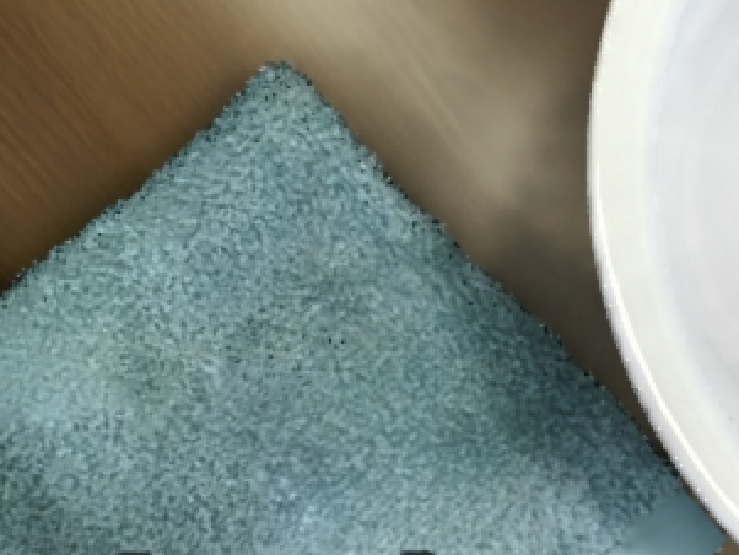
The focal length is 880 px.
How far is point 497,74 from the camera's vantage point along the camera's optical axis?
24.4cm

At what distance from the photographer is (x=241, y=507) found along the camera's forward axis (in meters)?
0.21

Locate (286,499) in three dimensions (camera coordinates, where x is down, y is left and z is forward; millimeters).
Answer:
(55, 21, 213)

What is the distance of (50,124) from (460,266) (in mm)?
113

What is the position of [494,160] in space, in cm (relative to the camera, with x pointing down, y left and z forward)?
(-3.1, -3.2, 24.4)

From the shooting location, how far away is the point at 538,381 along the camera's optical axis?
21.5cm

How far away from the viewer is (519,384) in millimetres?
215

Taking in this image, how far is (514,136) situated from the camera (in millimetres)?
244

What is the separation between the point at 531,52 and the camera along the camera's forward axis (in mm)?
245

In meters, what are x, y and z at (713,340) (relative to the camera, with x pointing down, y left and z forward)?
(0.017, -0.087, 0.239)

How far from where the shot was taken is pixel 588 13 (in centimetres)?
24.8

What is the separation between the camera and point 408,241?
214mm

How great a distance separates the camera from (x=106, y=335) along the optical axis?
20.2cm
